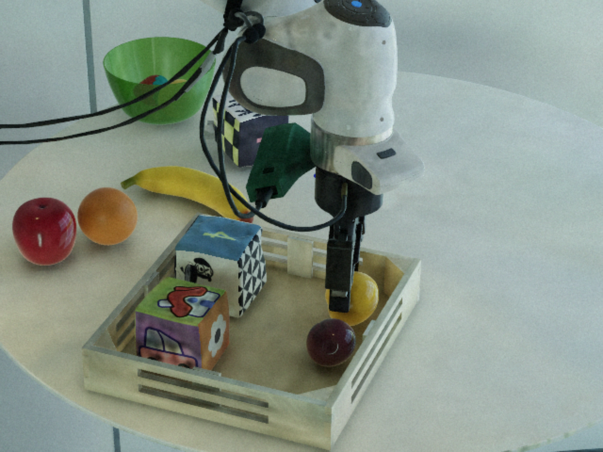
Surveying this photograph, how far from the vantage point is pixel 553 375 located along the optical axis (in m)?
1.80

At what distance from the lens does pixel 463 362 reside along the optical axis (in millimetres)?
1820

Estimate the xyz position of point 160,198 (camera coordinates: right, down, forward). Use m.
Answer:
(-0.180, -0.036, 2.116)

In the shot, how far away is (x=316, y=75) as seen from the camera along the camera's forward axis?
1.67m

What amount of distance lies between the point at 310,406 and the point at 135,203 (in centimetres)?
53.3

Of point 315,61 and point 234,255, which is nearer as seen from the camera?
point 315,61

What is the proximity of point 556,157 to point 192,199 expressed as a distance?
497 millimetres

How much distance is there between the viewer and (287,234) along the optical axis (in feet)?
6.36

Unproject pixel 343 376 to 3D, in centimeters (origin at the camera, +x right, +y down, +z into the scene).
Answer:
(4.3, 15.5, 170.3)

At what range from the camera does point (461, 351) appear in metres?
1.84

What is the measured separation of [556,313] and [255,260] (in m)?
0.35

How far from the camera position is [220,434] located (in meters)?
1.71

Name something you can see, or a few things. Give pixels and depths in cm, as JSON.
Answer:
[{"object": "red apple", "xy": [35, 224], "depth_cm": 193.5}, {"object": "dark plum", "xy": [336, 347], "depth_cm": 176.9}, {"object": "orange fruit", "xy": [105, 223], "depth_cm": 197.4}]

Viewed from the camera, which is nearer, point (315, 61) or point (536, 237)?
point (315, 61)

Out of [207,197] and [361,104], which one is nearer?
[361,104]

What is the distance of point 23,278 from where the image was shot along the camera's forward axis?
195.4cm

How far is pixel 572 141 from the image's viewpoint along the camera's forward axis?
2256 millimetres

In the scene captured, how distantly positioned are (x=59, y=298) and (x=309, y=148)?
0.36 meters
